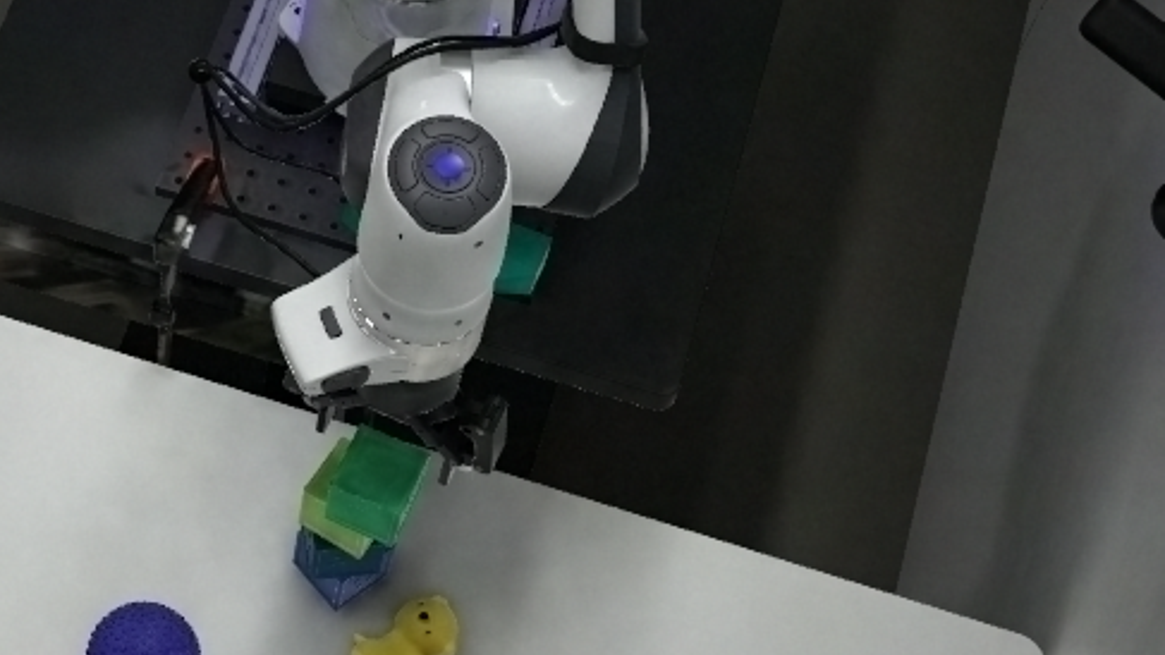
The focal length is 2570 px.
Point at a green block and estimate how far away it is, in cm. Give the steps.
Pixel: (369, 491)
Edges: (356, 530), (397, 437)
Size in the image = √((397 - 356)² + (530 - 437)²) = 102 px
Physical size ≈ 7.4 cm
Depth = focal length × physical size / size in the image = 2570 × 7.4 / 102 = 186.5 cm
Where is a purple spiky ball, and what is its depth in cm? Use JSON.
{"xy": [139, 653], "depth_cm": 185.8}
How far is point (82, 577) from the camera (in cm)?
197.5
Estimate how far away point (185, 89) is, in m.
2.062
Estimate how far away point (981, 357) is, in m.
2.755
